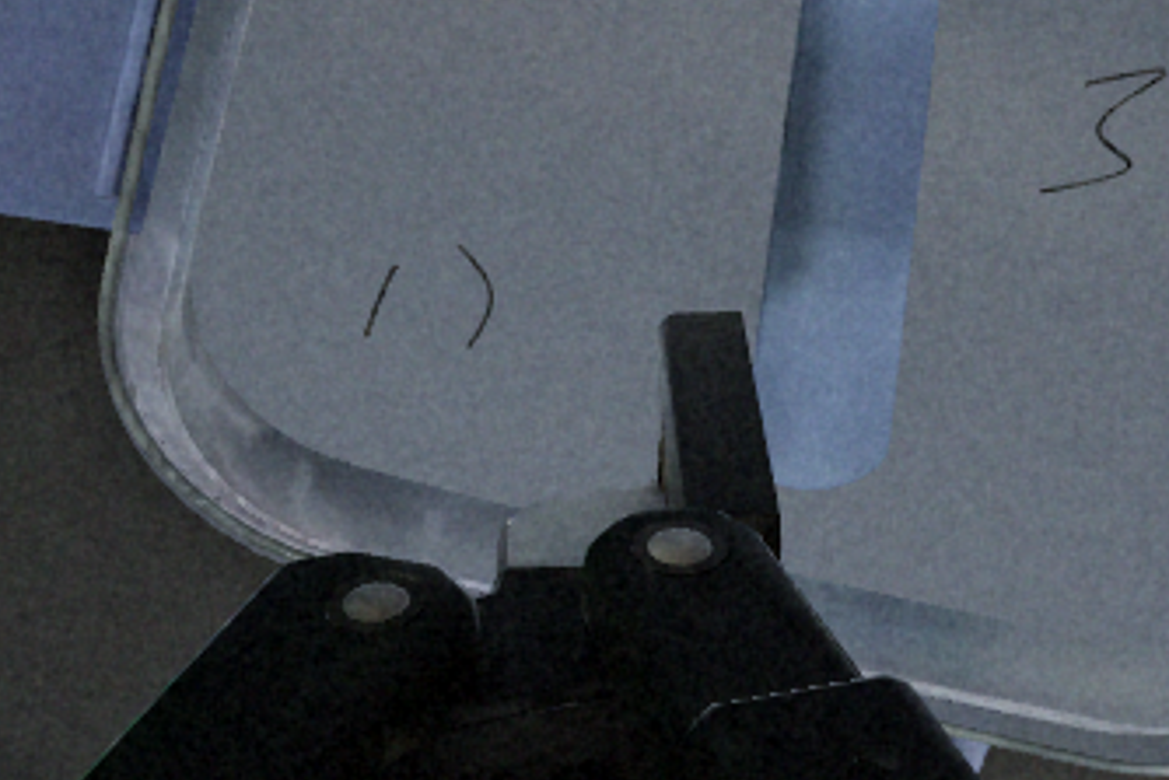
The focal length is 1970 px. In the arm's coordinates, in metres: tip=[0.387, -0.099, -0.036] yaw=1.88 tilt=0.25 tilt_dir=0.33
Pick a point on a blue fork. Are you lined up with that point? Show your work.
Blue fork: pixel (841, 43)
Going straight down, the gripper lands at: (899, 135)
Error right in the image ≈ -0.007 m
Error up in the image ≈ 0.012 m
Image right, in the arm's axes = (cos(yaw), sin(yaw)) = (cos(1.88), sin(1.88)) = (-0.304, 0.953)
Image up, in the arm's axes = (-sin(yaw), cos(yaw)) = (-0.953, -0.304)
Move = error right × image right + error up × image up = -0.007 × (-0.304, 0.953) + 0.012 × (-0.953, -0.304) = (-0.009, -0.010) m
Goal = tip + move = (0.387, -0.099) + (-0.009, -0.010) = (0.378, -0.109) m
Distance to move = √((-0.009)² + (-0.010)²) = 0.013 m
Lined up (within 0.02 m)? 0.013 < 0.02, so yes
